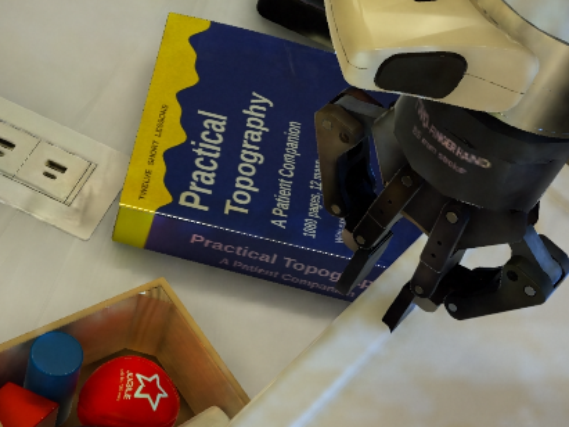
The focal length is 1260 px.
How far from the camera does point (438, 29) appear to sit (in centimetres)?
44.8

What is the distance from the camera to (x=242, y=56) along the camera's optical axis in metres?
0.887

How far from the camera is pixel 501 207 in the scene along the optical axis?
52.1cm

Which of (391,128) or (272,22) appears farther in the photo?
(272,22)

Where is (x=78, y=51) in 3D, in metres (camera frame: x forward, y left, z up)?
(0.915, 0.150, 0.117)

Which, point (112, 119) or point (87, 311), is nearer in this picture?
point (87, 311)

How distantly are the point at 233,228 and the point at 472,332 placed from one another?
7.92 inches

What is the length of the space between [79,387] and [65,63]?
26.9 cm

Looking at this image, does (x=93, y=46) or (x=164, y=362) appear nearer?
(x=164, y=362)

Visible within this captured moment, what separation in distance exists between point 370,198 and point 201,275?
9.30 inches

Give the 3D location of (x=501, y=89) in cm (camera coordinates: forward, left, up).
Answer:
(45.8, -7.9, 4.5)

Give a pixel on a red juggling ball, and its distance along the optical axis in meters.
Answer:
[147, 411], 0.690 meters

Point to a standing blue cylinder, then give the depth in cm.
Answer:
[60,361], 68.0 cm

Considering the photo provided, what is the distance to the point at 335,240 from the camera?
2.644ft

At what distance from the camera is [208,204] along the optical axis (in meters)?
0.800

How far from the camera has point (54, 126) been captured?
2.827ft

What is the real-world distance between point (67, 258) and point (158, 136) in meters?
0.100

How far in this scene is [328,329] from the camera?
2.034 feet

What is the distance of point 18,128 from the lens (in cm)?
85.4
